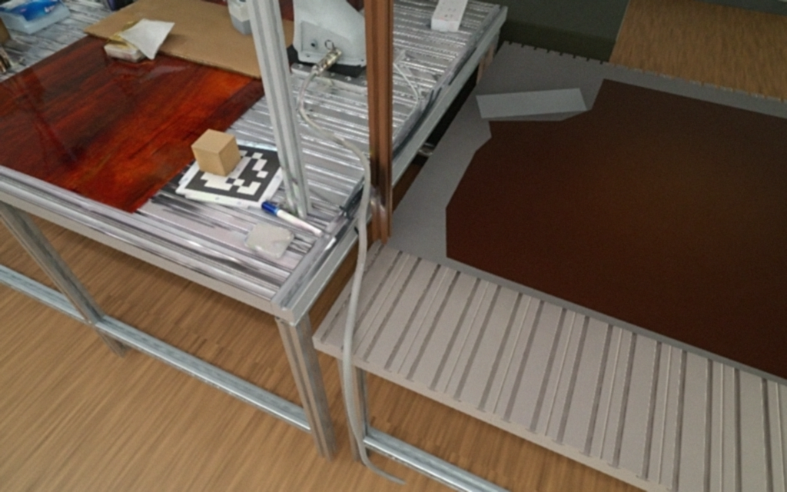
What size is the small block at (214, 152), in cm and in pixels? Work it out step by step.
Physical size ≈ 9.5 cm
Edge pixels: (191, 146), (241, 159)
Size in the image = sqrt((241 - 191)^2 + (159 - 146)^2) = 52 px
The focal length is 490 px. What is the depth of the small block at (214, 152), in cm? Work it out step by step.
Depth = focal length * physical size / size in the image = 490 * 9.5 / 52 = 89.5 cm
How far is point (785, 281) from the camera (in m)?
0.92
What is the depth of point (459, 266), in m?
0.93
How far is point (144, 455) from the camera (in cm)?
132.5
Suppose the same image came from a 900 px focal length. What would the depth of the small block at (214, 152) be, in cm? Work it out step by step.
Depth = focal length * physical size / size in the image = 900 * 9.5 / 52 = 164.4 cm
